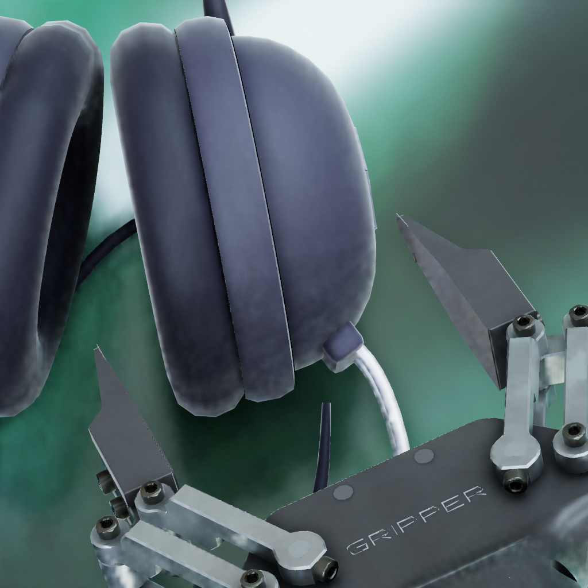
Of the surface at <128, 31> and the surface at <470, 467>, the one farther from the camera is the surface at <128, 31>.
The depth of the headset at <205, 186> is 23 inches.
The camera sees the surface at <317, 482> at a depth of 24 inches.
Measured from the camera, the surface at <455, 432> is 21 inches away.
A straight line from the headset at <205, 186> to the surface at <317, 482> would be 3 inches long.
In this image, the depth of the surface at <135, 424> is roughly 22 inches.
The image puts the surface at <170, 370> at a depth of 24 inches.
